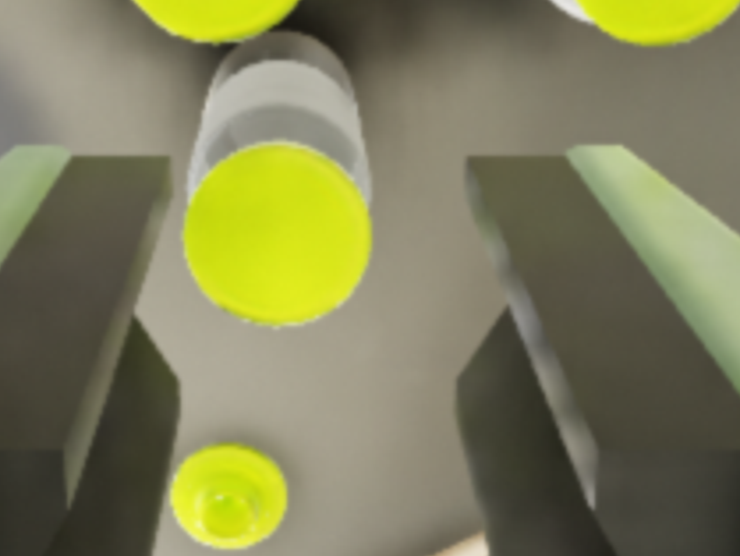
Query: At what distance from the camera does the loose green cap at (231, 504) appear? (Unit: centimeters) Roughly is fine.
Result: About 19 cm from the camera.
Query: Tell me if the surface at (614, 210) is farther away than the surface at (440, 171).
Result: no
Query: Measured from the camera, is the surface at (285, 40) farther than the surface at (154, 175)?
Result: yes
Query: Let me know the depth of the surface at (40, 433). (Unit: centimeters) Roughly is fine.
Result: Depth: 6 cm.
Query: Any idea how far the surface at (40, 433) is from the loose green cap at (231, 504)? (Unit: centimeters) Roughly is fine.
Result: My estimate is 14 cm.
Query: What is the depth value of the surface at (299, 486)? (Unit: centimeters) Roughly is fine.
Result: 19 cm or so.
